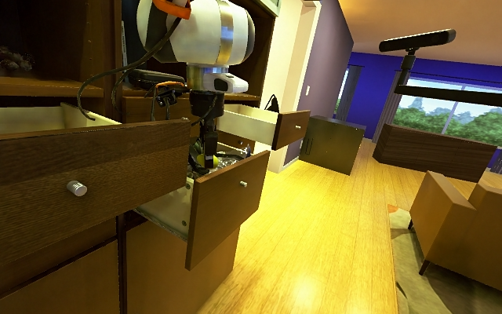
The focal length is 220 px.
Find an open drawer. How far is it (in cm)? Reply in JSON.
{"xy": [215, 203], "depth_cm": 51.0}
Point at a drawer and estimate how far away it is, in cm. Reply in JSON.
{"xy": [295, 129], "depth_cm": 85.1}
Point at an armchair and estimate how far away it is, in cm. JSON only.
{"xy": [467, 231], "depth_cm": 149.1}
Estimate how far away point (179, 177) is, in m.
0.386
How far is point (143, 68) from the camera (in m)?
0.899
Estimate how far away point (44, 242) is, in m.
0.233
